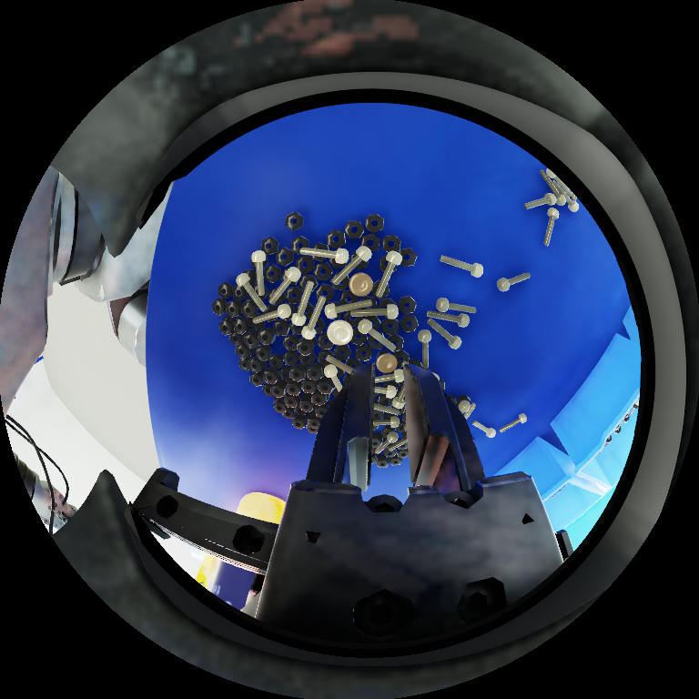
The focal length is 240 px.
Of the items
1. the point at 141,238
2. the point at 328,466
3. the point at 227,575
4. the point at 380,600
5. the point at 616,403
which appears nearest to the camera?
the point at 380,600

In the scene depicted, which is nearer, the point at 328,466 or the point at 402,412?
the point at 328,466

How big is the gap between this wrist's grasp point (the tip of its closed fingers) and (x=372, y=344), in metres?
0.014

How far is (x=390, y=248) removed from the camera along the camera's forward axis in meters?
0.093

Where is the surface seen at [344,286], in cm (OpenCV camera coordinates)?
(-0.2, -2.7, 10.1)

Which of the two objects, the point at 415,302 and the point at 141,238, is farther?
the point at 141,238

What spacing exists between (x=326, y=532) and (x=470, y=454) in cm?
4.8

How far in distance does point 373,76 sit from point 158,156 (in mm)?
17

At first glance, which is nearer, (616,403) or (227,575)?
(616,403)

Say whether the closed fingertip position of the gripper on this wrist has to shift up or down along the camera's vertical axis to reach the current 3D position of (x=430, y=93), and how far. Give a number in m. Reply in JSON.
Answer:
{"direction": "up", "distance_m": 0.025}

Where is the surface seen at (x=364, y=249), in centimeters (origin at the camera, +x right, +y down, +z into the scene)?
(0.6, -3.9, 8.9)

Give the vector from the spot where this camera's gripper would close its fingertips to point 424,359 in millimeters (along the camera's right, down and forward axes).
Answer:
(20, -4, 6)

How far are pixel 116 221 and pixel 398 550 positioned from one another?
0.121ft

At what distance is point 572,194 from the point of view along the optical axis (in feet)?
0.223

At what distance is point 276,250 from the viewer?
9.7 cm

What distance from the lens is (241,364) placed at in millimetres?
122

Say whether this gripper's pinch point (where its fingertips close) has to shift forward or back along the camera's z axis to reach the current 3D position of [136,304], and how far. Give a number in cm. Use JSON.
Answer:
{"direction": "forward", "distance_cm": 7.2}

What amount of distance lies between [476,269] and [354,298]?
55 millimetres

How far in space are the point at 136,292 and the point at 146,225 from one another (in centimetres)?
9.3

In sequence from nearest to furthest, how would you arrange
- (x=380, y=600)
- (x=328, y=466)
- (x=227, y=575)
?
(x=380, y=600), (x=328, y=466), (x=227, y=575)

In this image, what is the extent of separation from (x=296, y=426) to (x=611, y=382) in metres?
0.207

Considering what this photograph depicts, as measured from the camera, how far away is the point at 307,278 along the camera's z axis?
0.101 meters

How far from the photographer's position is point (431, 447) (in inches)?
2.23

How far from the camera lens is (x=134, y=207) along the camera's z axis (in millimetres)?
10

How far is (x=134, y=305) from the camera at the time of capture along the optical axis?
0.179 metres

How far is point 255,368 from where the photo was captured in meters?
0.118

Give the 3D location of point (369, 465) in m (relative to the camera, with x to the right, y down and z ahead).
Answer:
(0.005, 0.032, 0.061)
